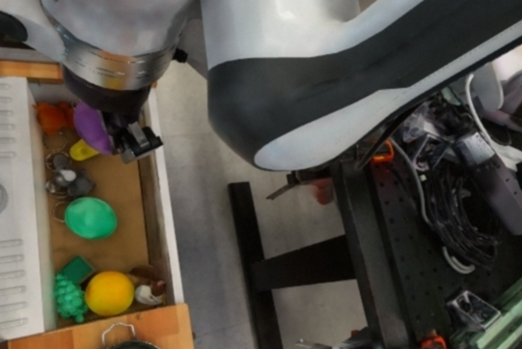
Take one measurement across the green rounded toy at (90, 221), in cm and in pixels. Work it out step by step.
Real size ≈ 5.8 cm
Opposite edges: (90, 197), (90, 238)
Apparent size = 238 − 197 = 41 px
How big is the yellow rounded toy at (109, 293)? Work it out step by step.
Real size ≈ 6.1 cm
Opposite edges: (93, 278), (125, 309)
Apparent size = √((125 − 93)² + (309 − 278)²) = 45 px
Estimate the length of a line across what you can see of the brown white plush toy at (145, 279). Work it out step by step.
Real size ≈ 6.3 cm
Opposite edges: (138, 264), (157, 304)
Apparent size = √((157 − 138)² + (304 − 264)²) = 44 px
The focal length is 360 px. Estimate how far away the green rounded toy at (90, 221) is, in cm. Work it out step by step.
Depth = focal length × real size ÷ apparent size = 360 × 5.8 ÷ 41 = 50.9 cm
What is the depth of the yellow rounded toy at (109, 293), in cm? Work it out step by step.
Depth = focal length × real size ÷ apparent size = 360 × 6.1 ÷ 45 = 48.8 cm
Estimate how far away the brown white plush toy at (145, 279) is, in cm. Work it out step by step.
Depth = focal length × real size ÷ apparent size = 360 × 6.3 ÷ 44 = 51.5 cm
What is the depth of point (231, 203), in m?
1.147
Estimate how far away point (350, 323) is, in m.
1.237
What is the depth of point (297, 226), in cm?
124.0
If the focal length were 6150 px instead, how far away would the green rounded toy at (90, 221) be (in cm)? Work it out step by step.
Depth = focal length × real size ÷ apparent size = 6150 × 5.8 ÷ 41 = 870.0 cm
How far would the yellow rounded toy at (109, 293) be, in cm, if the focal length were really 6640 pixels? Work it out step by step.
Depth = focal length × real size ÷ apparent size = 6640 × 6.1 ÷ 45 = 900.1 cm
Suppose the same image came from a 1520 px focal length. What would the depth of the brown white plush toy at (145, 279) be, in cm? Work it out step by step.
Depth = focal length × real size ÷ apparent size = 1520 × 6.3 ÷ 44 = 217.6 cm
